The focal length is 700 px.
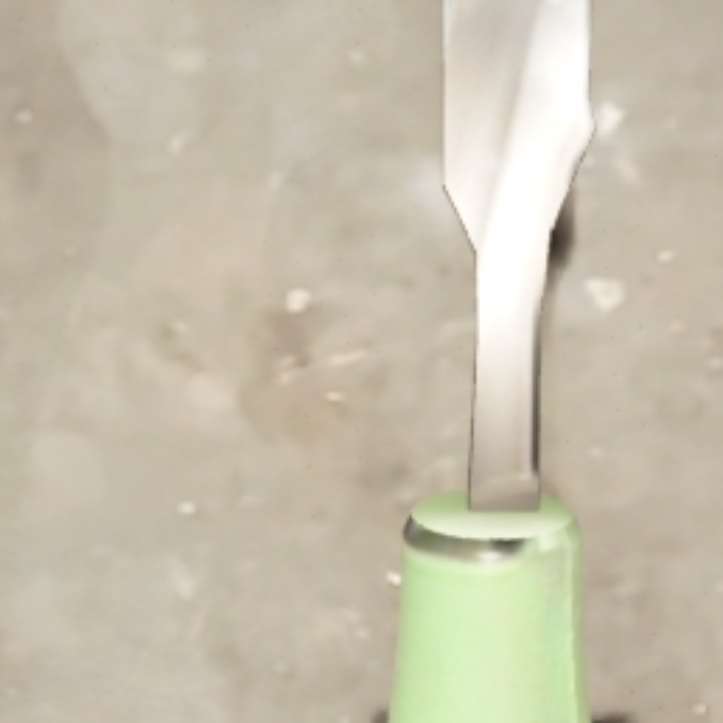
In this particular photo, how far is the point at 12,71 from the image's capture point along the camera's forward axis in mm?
162

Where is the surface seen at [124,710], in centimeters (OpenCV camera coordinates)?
(-4.9, 7.7, 17.8)

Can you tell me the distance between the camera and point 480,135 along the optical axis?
0.285 feet

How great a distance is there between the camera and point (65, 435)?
0.17m

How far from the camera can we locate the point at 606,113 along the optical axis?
132mm

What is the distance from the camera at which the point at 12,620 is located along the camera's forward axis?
0.18m

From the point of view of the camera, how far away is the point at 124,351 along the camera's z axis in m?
0.17

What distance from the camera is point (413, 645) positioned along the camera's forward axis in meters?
0.09

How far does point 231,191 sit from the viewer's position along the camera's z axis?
0.506ft

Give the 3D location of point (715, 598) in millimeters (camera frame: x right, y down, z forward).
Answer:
(77, 50, 141)

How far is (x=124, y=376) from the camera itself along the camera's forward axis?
16.6 cm

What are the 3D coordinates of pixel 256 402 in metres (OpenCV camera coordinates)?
(-0.020, 0.007, 0.160)
